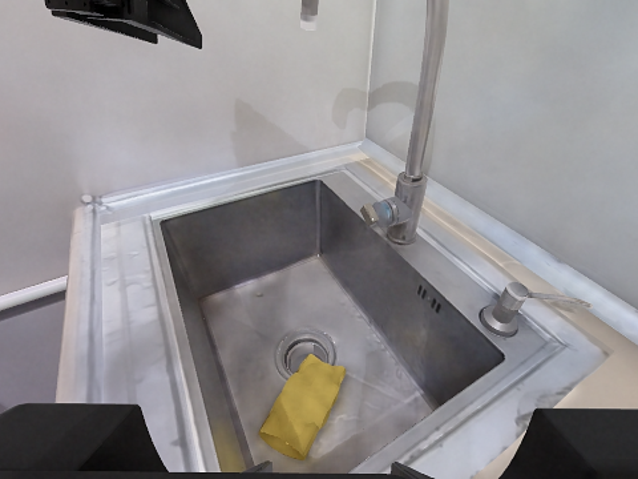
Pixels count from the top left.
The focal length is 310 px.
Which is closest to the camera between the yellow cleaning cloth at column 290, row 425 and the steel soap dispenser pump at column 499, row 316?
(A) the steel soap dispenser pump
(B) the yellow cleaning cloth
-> A
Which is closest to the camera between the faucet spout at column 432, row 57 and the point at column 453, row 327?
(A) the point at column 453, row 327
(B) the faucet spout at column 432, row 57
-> B
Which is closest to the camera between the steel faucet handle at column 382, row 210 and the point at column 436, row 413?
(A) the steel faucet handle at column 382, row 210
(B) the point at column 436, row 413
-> B
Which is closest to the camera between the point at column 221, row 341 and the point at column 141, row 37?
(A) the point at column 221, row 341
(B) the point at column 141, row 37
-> B
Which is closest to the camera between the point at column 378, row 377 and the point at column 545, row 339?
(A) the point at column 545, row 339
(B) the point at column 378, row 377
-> A
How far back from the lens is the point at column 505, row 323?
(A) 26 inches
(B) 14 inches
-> B
